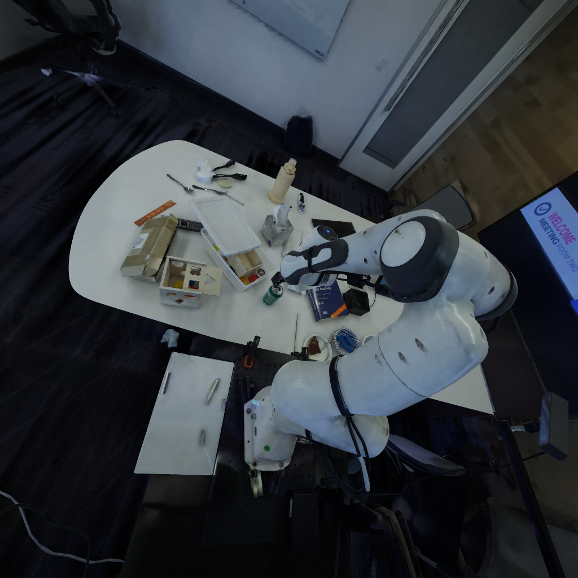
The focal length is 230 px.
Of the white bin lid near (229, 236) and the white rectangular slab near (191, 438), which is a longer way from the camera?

the white bin lid

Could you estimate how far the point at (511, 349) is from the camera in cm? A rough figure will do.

143 cm

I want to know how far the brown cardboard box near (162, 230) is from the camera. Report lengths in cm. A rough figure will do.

92 cm

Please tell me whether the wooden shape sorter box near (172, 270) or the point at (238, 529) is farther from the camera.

the wooden shape sorter box near (172, 270)

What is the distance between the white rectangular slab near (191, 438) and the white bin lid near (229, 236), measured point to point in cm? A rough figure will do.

76 cm

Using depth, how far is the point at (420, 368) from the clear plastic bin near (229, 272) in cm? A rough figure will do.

86 cm

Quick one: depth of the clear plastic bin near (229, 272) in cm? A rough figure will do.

102 cm

